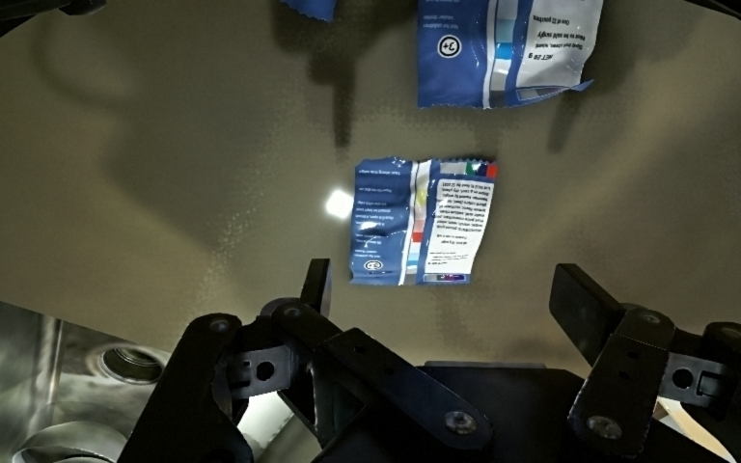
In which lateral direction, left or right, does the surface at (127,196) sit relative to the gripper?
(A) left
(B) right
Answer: (A) left
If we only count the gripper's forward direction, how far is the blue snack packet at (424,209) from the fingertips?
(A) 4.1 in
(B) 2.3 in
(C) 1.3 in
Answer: (C) 1.3 in
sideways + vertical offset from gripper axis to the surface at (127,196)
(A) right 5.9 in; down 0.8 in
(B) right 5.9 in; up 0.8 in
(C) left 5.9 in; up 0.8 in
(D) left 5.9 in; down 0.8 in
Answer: (C) left 5.9 in; up 0.8 in
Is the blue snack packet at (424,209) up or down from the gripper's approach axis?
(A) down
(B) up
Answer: (B) up
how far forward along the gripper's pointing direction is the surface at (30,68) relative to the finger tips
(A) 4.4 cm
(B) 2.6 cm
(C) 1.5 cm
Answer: (B) 2.6 cm
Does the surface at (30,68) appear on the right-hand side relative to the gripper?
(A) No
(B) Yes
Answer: (A) No
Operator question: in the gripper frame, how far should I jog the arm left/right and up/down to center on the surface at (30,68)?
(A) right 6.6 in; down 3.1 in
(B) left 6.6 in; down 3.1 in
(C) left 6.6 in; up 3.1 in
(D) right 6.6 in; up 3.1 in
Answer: (C) left 6.6 in; up 3.1 in
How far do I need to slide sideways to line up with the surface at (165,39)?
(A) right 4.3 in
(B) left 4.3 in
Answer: (B) left 4.3 in
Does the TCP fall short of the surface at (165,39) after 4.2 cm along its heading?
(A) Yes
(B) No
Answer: (B) No
